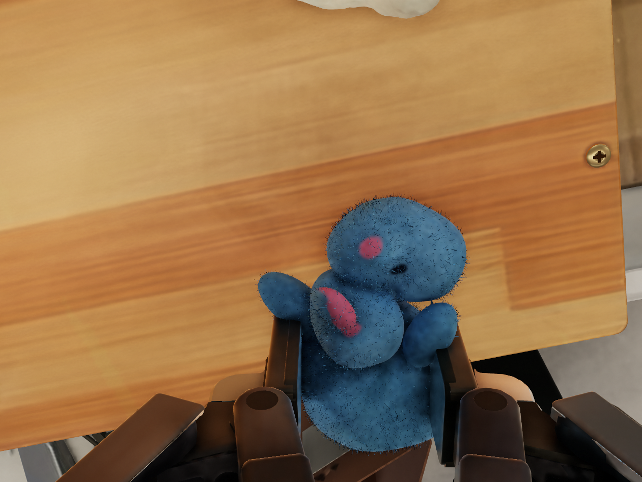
- From where this photo was taken, how far away is the blue plush toy at [391, 242]? Give it in m. Round it. Number only.
= 0.16
- How far are the blue plush toy at [391, 242] and the point at [136, 300] from each other? Give it in m. Round it. Number only.
= 0.10
- Is the point at [184, 95] out past 0.3 m from the camera? (yes/no)
= No.
- How far is the point at [217, 79] from me, looking through this camera? Give it in m. Round it. Number only.
= 0.20
- Camera distance of the point at [136, 300]? Give it in m. Round it. Number only.
= 0.23
